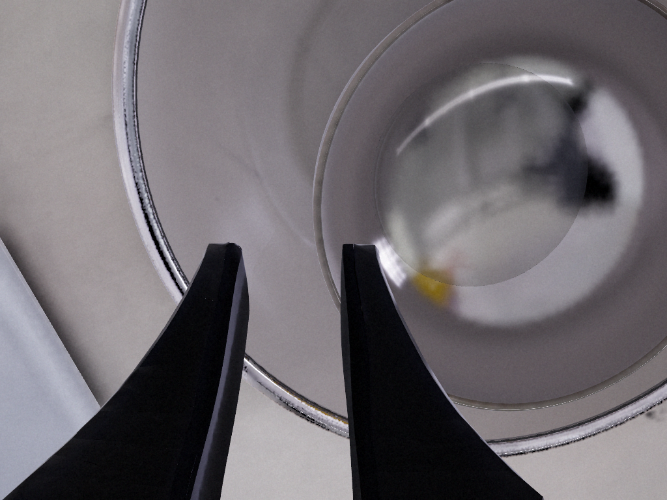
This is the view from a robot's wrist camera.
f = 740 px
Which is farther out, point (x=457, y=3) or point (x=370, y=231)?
Point (x=370, y=231).
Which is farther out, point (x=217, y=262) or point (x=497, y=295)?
Point (x=497, y=295).
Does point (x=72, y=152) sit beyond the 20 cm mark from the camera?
Yes.
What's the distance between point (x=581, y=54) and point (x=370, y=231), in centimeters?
Around 9.4 cm.
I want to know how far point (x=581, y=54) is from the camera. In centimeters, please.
Around 25.2 cm.
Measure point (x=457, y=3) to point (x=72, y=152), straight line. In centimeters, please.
Around 14.6 cm.
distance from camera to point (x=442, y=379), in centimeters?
Around 24.5 cm.
